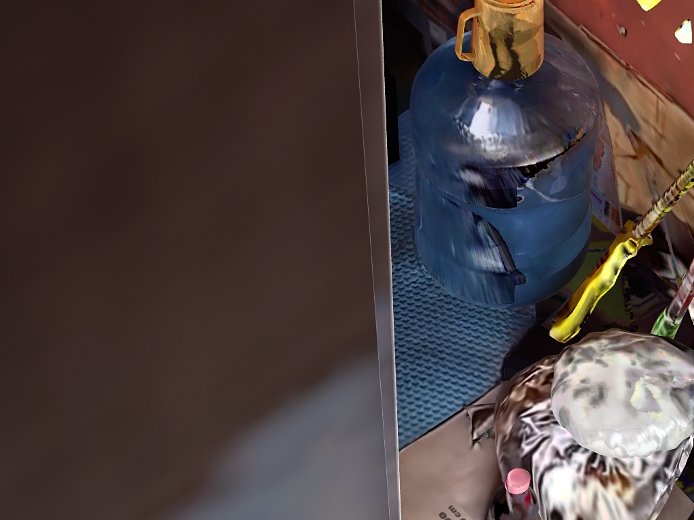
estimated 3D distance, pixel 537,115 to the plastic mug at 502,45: 0.12 metres.
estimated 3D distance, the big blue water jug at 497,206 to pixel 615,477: 0.41 metres.
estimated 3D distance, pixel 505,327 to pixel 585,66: 0.42 metres.
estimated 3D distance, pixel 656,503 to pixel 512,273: 0.44 metres.
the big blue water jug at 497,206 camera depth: 2.64 metres.
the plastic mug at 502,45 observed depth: 2.52 metres.
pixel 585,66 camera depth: 2.66 metres.
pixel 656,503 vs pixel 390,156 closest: Pixel 656,503.
